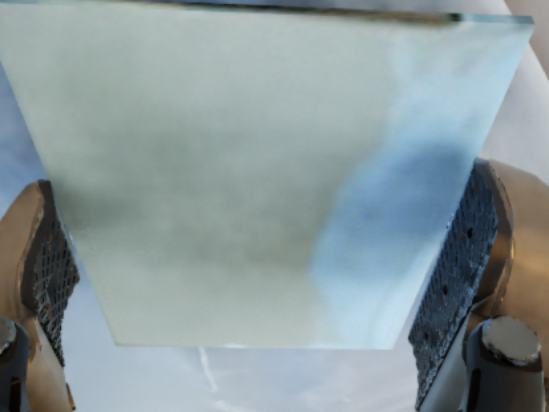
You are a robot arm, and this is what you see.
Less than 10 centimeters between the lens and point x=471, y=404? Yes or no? Yes.
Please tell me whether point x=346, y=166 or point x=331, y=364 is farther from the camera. Point x=331, y=364.
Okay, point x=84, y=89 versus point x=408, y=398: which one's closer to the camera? Point x=84, y=89.
